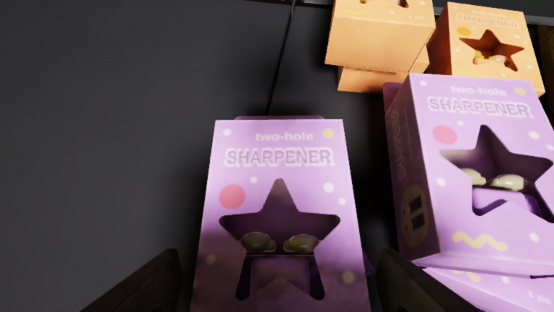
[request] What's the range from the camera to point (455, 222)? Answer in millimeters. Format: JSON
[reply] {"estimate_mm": 83}
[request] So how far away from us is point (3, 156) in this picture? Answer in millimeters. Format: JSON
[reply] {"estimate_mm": 169}
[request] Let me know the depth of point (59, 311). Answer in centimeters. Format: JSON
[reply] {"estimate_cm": 12.7}
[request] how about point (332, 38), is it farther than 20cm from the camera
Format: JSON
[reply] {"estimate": false}
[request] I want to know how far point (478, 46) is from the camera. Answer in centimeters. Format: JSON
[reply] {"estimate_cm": 20.9}
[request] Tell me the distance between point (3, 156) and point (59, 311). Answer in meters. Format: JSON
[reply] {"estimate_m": 0.112}
